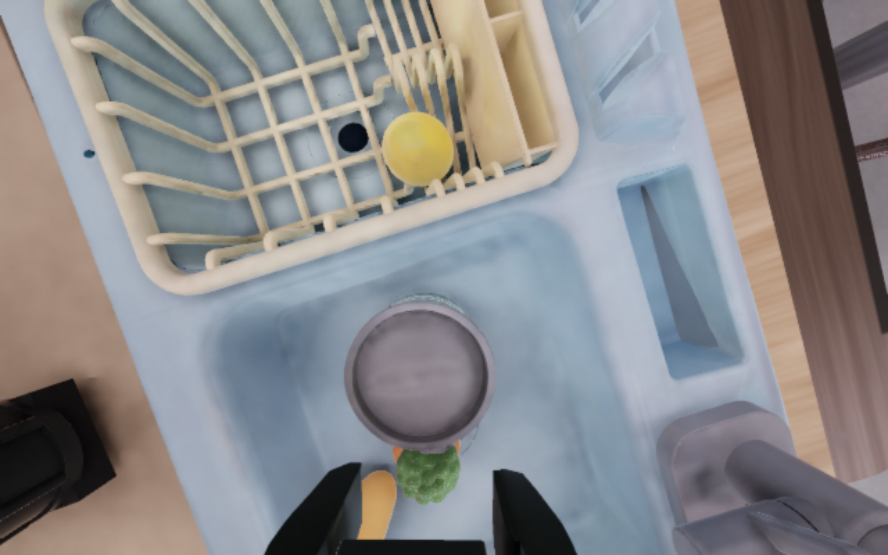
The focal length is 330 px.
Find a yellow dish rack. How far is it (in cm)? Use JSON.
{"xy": [527, 107], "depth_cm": 15.1}
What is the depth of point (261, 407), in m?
0.164
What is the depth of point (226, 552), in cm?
14.7
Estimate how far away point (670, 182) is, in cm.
15.5
